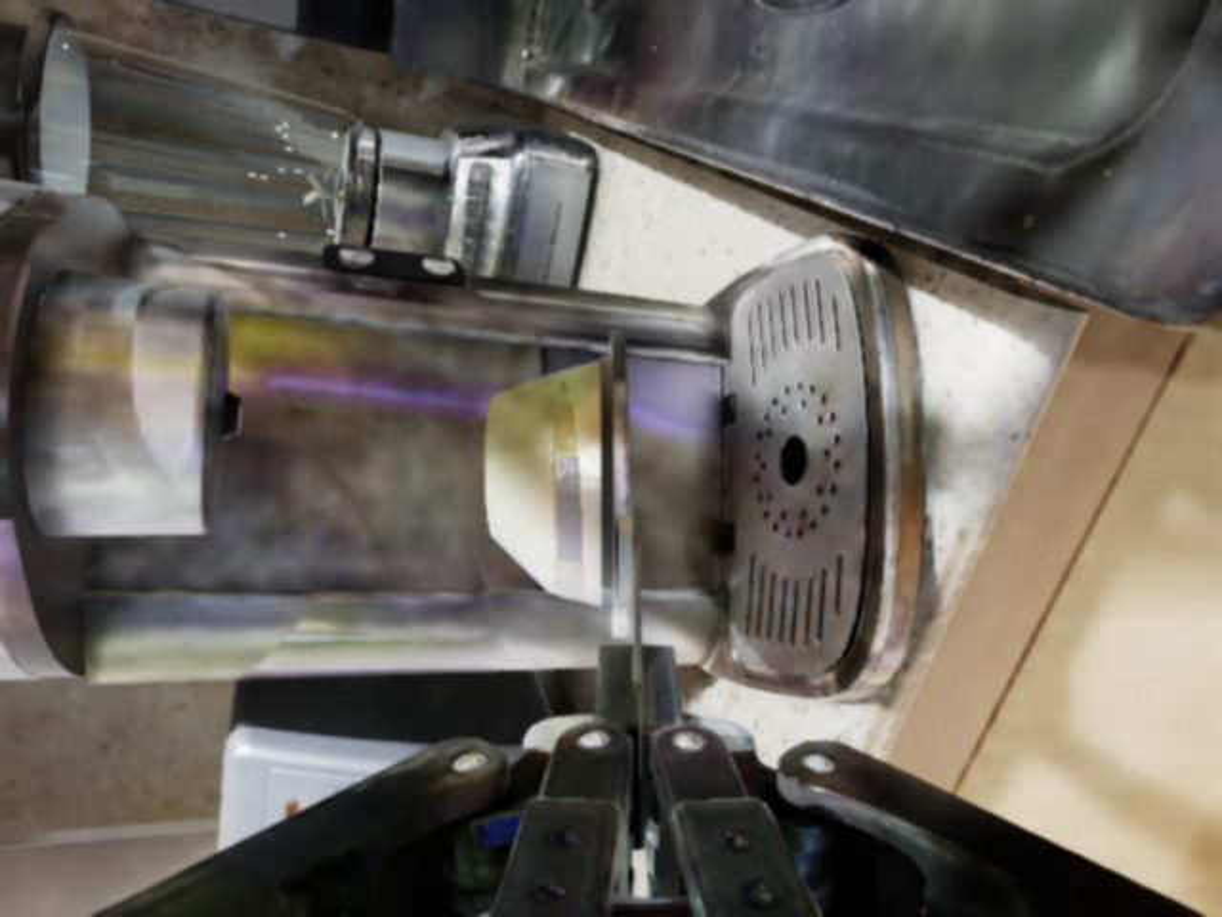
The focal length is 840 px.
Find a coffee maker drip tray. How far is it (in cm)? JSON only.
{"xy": [818, 341], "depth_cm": 29.7}
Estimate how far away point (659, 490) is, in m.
0.343
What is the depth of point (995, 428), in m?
0.254
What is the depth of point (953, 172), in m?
0.184
